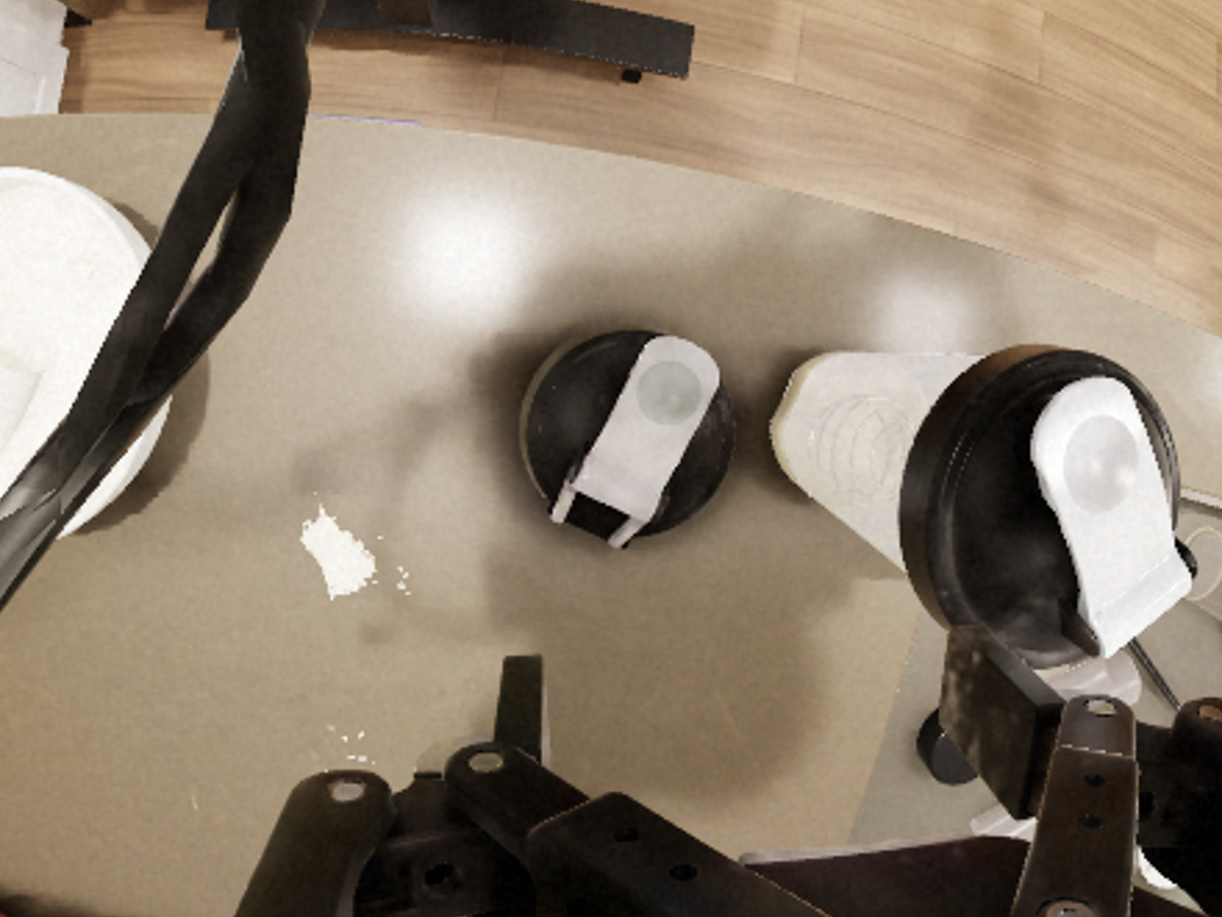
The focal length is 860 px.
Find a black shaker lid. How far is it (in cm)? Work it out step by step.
Position in the image: (629, 434)
Endpoints: (585, 330), (669, 530)
Size in the image = √((669 − 585)² + (530 − 330)²) = 217 px
Physical size ≈ 9.5 cm
Distance = focal length × physical size ÷ size in the image = 860 × 9.5 ÷ 217 = 37.6 cm
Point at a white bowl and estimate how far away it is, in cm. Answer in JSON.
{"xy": [18, 176], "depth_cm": 27.5}
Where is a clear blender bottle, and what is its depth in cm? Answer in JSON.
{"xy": [834, 418], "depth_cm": 31.3}
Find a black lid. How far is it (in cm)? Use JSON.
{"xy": [1059, 548], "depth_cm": 19.9}
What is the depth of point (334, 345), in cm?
37.1
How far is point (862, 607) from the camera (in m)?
0.423
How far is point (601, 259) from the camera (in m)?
0.367
